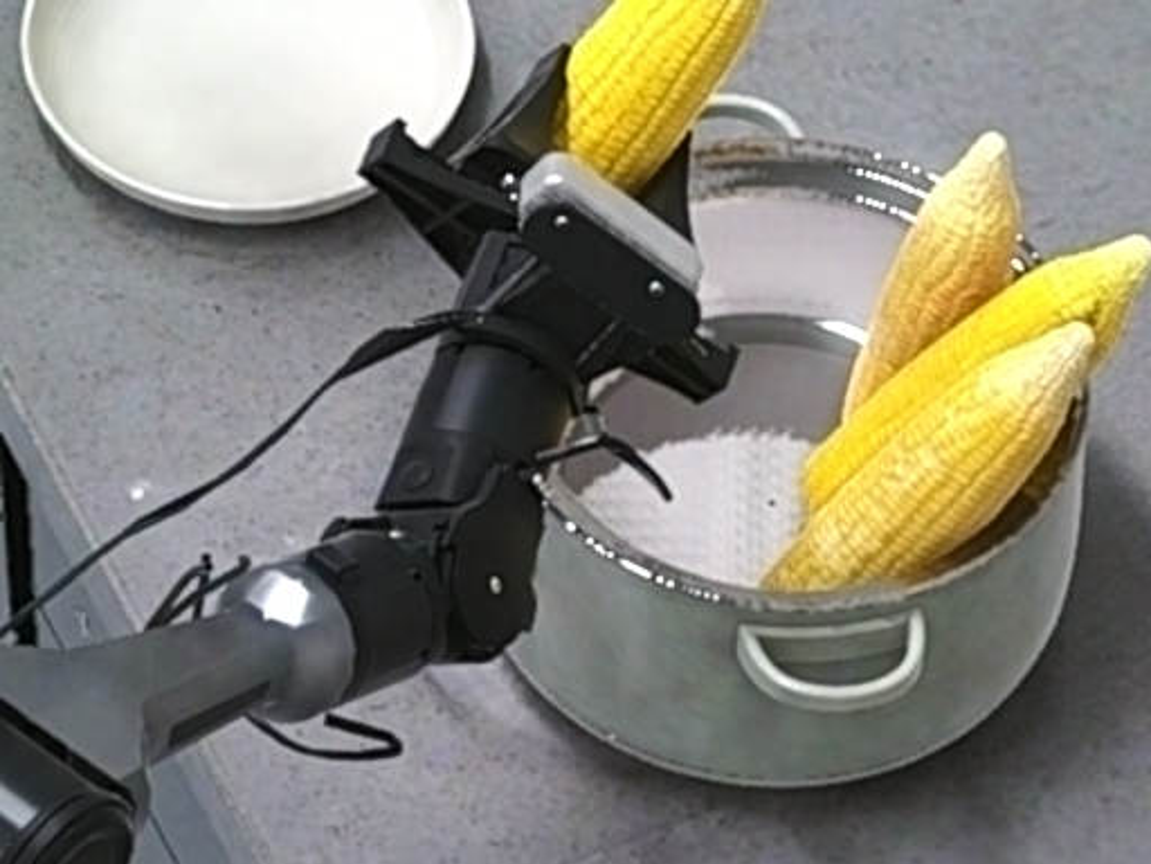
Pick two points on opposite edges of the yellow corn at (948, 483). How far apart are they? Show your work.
Actual span ≈ 4.9 cm
Edge pixels: (899, 432), (986, 524)
Span in pixels = √((986 − 899)² + (524 − 432)²) = 127 px
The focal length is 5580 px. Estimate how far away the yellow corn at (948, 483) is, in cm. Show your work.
Distance = focal length × actual span / span in pixels = 5580 × 4.9 / 127 = 215.3 cm
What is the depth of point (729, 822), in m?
2.26
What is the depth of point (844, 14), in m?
2.52
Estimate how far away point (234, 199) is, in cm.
243.0
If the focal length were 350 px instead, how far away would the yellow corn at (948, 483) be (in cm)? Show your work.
Distance = focal length × actual span / span in pixels = 350 × 4.9 / 127 = 13.5 cm
